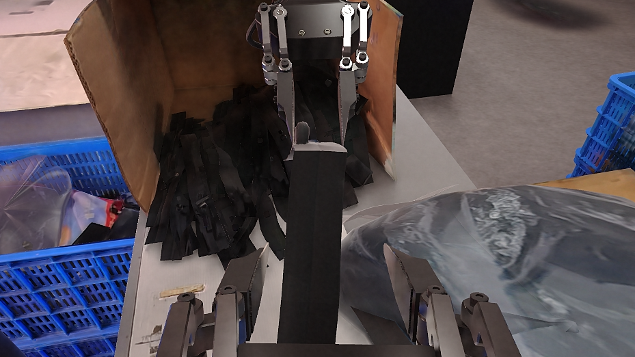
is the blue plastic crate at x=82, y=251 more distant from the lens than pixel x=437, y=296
Yes
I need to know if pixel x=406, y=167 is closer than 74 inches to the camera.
Yes
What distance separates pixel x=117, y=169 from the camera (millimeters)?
1160 millimeters
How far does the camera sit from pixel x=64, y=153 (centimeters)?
109.8 centimeters
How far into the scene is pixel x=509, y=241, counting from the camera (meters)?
0.442 meters
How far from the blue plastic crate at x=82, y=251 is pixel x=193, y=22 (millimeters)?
545 millimeters
